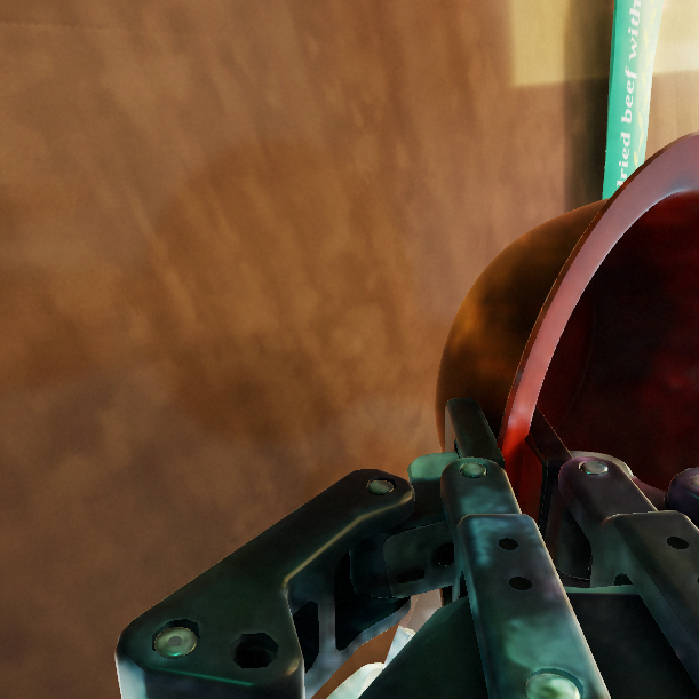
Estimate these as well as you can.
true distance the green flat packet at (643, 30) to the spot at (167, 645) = 11.6 inches.
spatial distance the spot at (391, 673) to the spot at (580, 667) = 0.9 inches.
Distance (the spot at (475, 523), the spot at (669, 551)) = 1.1 inches.
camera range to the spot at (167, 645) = 3.1 inches.
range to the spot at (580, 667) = 2.7 inches.
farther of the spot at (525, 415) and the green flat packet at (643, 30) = The green flat packet at (643, 30).
